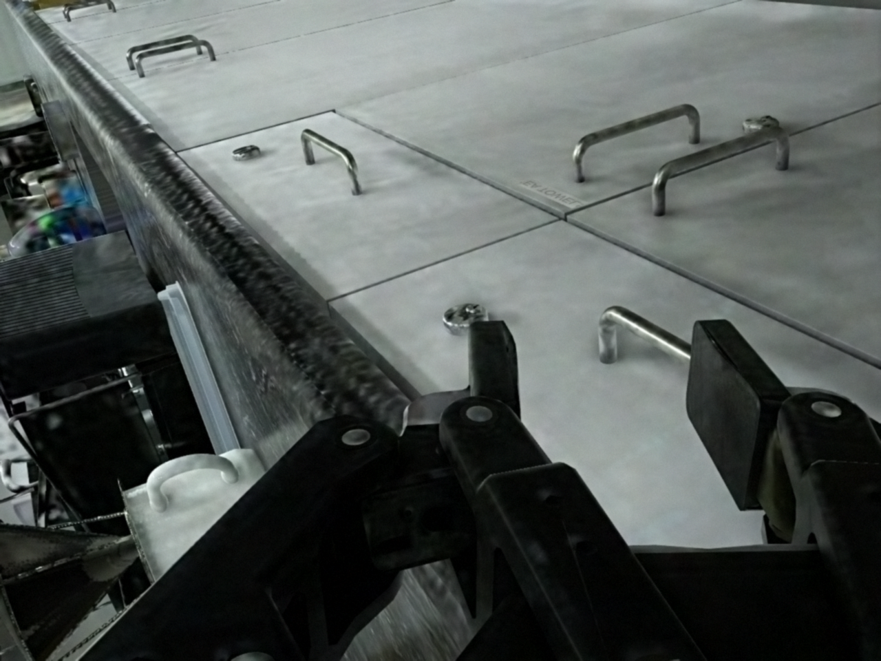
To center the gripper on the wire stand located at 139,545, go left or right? Left, that's it.
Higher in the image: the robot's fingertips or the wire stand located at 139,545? The robot's fingertips are higher in the image.
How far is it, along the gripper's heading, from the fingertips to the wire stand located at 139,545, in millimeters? 273 mm more.
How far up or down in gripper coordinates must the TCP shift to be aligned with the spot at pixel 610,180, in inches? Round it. It's 2 in down.
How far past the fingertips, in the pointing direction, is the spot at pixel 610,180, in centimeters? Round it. The spot at pixel 610,180 is 40 cm ahead.
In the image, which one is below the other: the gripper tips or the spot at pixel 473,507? In the image, the spot at pixel 473,507 is below the gripper tips.
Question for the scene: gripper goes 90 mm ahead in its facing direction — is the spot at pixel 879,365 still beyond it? Yes
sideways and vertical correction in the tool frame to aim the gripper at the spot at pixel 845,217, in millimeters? Move 196 mm right and 48 mm down.
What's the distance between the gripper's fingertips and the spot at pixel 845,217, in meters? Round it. approx 0.36 m
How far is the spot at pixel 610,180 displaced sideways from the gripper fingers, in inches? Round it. About 3 in right.
